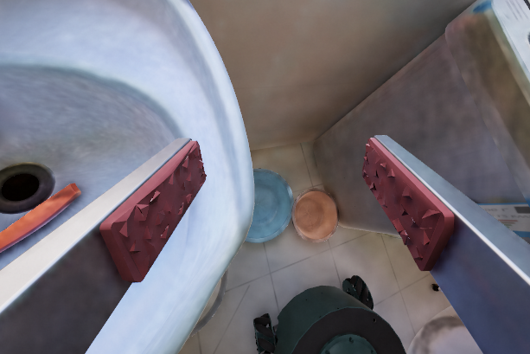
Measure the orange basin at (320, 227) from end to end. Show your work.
Real span ≈ 22.9 cm
Endpoints: (315, 188), (315, 242)
Span in the image = 242 - 188 = 54 px
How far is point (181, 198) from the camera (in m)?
0.060
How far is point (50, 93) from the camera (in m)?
0.208
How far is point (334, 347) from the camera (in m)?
0.619
